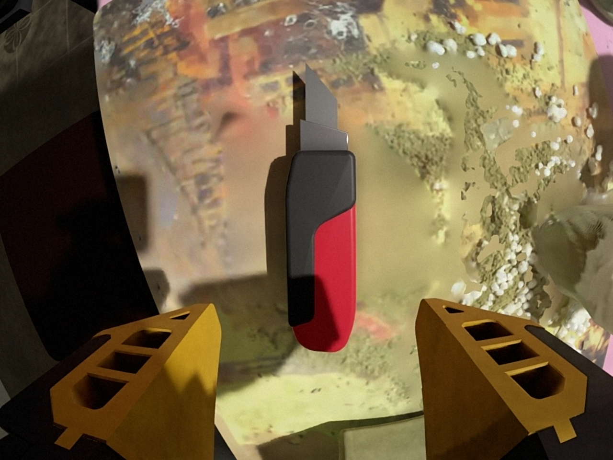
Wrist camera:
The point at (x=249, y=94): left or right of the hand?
left
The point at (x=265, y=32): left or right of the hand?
left
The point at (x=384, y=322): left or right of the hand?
right
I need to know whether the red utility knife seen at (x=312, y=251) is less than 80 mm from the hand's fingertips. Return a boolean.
true
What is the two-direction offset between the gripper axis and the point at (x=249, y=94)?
left 0.032 m and up 0.054 m
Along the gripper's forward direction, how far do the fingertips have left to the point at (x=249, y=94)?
0.085 m
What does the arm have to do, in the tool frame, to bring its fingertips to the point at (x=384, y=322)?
right 0.038 m, down 0.056 m and forward 0.046 m
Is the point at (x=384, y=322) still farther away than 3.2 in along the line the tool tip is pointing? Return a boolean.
false
